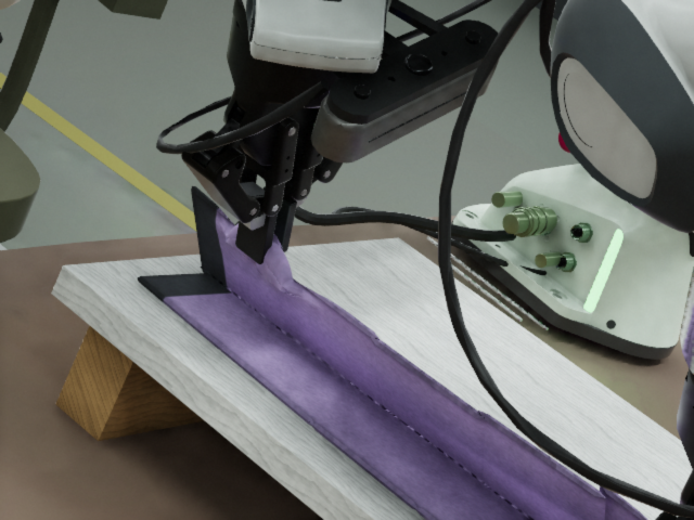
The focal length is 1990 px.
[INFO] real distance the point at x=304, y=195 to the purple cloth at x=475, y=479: 19.1 centimetres.
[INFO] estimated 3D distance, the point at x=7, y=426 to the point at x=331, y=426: 19.5 centimetres.
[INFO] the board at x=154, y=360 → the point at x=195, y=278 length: 10.3 centimetres.
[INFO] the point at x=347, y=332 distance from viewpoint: 114.2 centimetres.
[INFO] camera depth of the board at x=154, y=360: 114.4 centimetres.
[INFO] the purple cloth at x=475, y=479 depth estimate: 114.8 centimetres.
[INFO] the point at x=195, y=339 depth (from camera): 116.7 centimetres.
